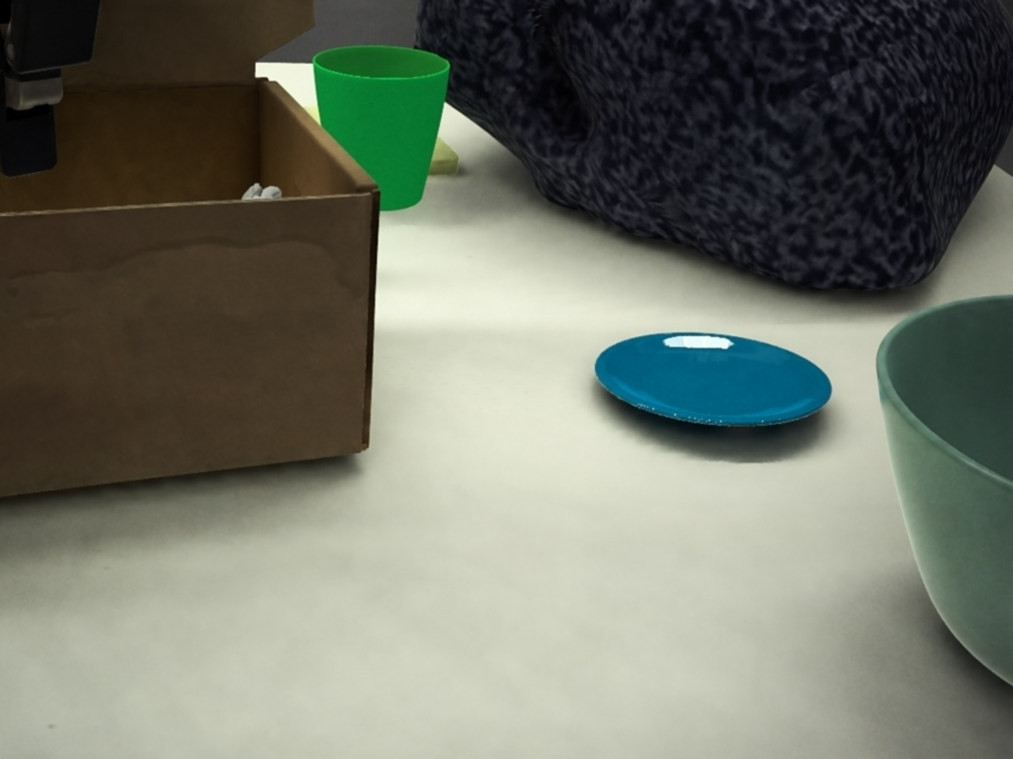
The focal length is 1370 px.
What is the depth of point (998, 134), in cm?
76.9
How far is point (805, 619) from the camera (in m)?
0.45
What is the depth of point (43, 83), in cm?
46.7
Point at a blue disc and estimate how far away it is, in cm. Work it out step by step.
Pixel: (717, 381)
Endpoints: (595, 362), (831, 395)
Size in pixels = sqrt((831 - 595)**2 + (395 - 362)**2) = 238 px
Actual size ~ 9.9 cm
Depth = focal length * actual size / size in pixels = 1370 * 9.9 / 238 = 57.0 cm
